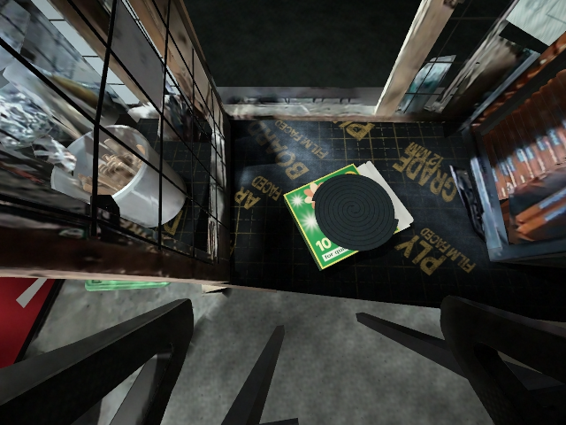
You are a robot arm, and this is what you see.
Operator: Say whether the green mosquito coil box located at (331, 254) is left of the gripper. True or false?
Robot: false
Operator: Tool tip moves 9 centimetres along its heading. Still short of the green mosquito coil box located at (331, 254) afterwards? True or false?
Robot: true
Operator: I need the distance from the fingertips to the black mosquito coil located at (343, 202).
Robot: around 27.4 centimetres
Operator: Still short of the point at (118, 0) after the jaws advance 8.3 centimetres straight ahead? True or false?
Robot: true
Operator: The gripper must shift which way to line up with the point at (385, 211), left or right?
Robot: right
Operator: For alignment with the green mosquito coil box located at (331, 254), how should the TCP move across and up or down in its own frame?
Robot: 5.9 centimetres to the right; 8.2 centimetres down
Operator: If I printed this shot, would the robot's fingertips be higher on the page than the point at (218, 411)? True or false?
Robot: true
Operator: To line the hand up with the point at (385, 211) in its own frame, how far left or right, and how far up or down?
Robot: 14.7 centimetres to the right; 2.3 centimetres down
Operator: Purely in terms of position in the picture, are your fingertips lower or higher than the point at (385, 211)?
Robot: lower
